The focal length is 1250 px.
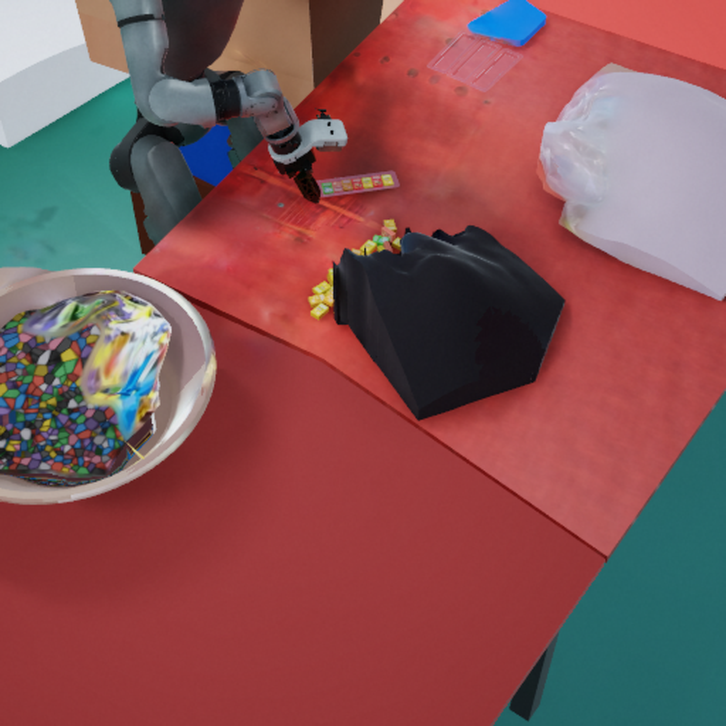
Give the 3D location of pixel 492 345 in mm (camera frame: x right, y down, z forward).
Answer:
(185, -25, 1783)

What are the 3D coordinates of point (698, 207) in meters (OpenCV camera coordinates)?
(0.529, -0.245, 1.975)

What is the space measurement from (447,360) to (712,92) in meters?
0.853

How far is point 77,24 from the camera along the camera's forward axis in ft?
10.524

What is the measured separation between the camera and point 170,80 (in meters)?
1.791

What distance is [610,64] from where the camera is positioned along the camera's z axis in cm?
230.7

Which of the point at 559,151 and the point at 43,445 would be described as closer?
the point at 43,445

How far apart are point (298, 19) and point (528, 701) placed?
4.134 feet

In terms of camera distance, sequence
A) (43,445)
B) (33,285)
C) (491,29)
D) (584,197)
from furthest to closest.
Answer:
1. (491,29)
2. (584,197)
3. (33,285)
4. (43,445)

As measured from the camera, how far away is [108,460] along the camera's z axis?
1665 millimetres

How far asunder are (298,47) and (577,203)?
0.612 meters

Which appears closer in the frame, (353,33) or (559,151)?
(559,151)

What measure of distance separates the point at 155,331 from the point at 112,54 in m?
0.971

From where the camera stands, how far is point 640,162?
203.3cm

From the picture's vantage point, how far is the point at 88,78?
3.242 m

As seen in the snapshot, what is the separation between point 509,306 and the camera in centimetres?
181.5

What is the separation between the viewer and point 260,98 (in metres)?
1.820

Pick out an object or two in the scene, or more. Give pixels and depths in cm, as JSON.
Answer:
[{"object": "black plastic bag", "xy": [458, 297], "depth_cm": 176.1}]
